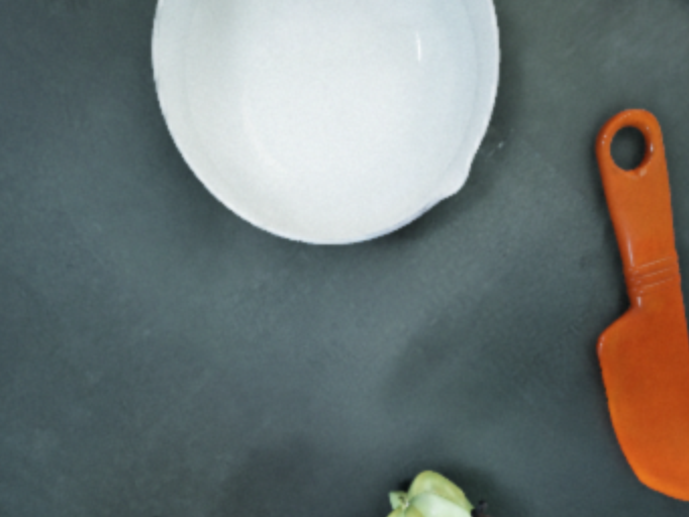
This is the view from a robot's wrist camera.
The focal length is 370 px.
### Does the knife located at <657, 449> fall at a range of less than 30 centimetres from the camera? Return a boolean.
True

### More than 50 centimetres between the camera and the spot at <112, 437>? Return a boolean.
False

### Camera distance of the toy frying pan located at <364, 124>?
~16.4 centimetres.

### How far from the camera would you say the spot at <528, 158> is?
~16.3 centimetres.

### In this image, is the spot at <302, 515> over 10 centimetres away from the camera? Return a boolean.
True

